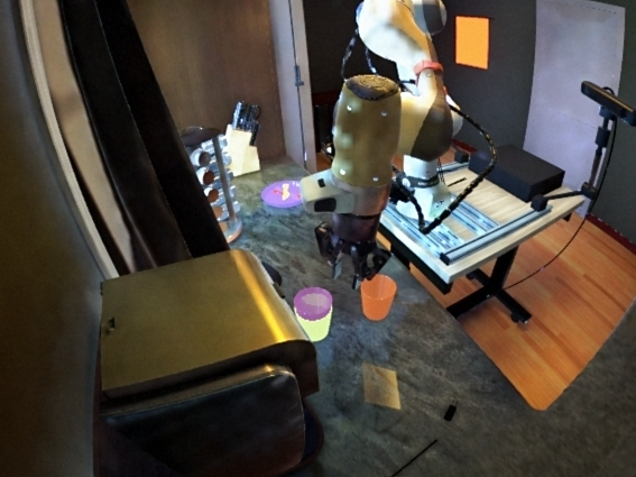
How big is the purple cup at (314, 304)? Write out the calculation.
Physical size ≈ 7.8 cm
Opposite edges: (294, 304), (332, 304)
Size in pixels = 332 - 294 = 38 px
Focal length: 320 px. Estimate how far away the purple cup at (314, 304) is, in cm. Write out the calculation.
Distance = focal length · physical size / size in pixels = 320 · 7.8 / 38 = 65.7 cm
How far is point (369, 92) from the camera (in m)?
0.347
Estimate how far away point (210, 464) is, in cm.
31.2
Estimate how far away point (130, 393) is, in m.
0.229
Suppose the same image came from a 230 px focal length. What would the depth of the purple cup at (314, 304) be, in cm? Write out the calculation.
Distance = focal length · physical size / size in pixels = 230 · 7.8 / 38 = 47.2 cm
